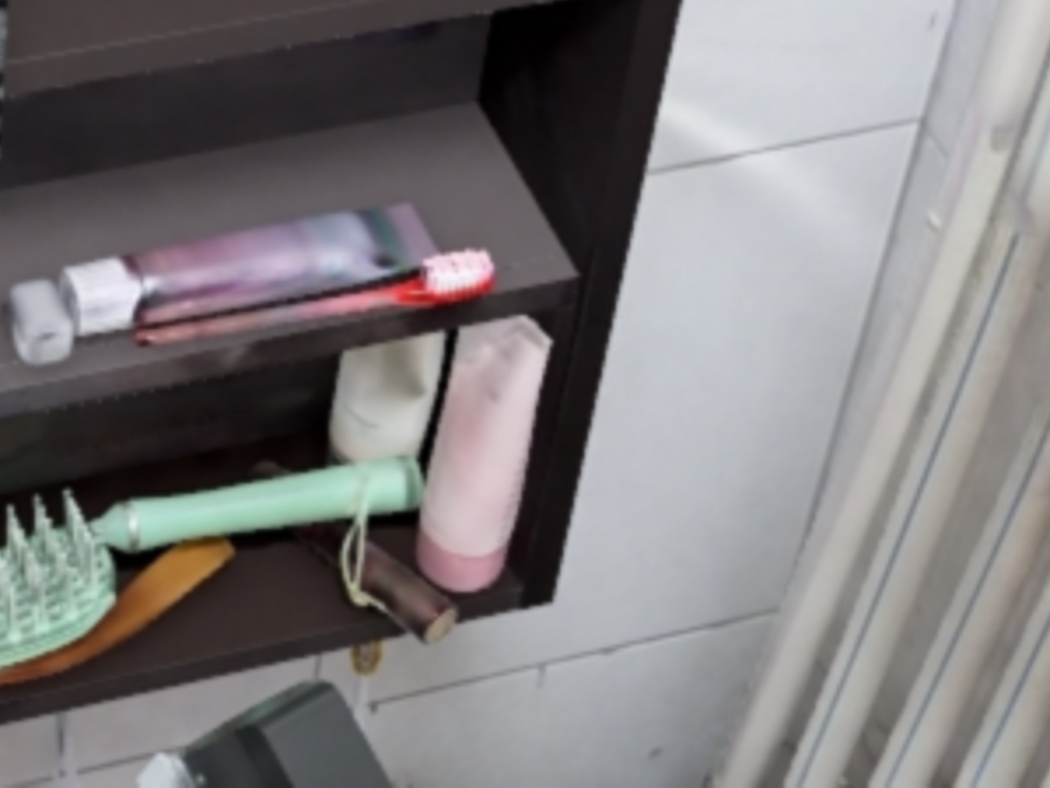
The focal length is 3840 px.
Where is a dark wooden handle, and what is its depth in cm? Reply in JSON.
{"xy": [386, 579], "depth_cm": 158.4}
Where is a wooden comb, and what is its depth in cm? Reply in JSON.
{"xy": [159, 593], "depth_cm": 158.1}
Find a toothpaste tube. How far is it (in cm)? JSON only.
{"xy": [295, 257], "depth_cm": 145.5}
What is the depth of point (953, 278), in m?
1.598
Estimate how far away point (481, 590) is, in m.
1.607
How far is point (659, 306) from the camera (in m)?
1.725
